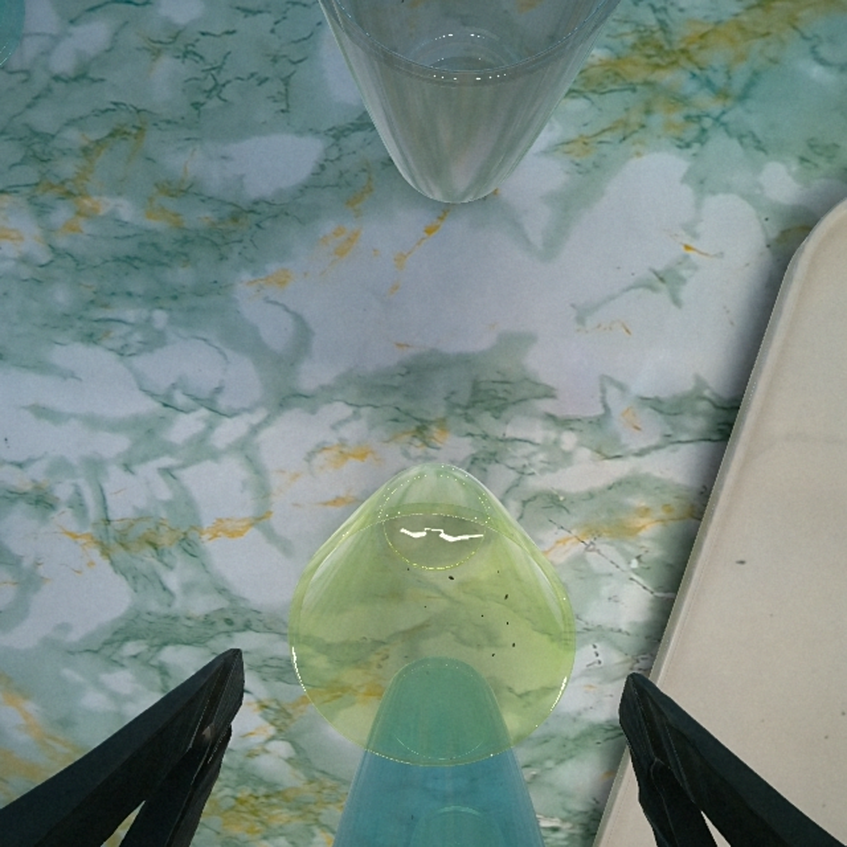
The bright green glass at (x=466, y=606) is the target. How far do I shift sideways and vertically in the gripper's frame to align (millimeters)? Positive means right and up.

13, -29

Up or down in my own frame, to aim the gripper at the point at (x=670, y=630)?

down

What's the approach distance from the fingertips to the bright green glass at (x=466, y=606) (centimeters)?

5.6

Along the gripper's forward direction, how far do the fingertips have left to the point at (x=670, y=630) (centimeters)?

6.8

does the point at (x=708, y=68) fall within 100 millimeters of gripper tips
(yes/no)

no

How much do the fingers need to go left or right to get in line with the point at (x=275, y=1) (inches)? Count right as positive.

-2.6

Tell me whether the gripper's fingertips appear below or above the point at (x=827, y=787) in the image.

above

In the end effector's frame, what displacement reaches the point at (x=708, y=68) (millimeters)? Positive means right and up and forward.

102, 175, 113

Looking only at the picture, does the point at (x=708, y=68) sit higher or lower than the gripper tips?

higher

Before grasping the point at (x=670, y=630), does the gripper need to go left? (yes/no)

no

